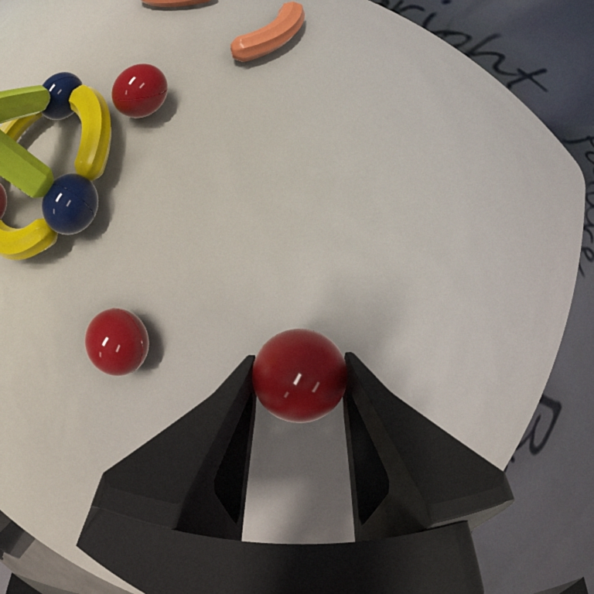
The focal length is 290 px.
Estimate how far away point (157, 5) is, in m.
0.136
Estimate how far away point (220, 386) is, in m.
0.084
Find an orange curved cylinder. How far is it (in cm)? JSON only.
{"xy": [281, 32], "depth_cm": 13.7}
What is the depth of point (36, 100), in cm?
9.4
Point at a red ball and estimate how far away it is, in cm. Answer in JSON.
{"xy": [301, 383], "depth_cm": 8.8}
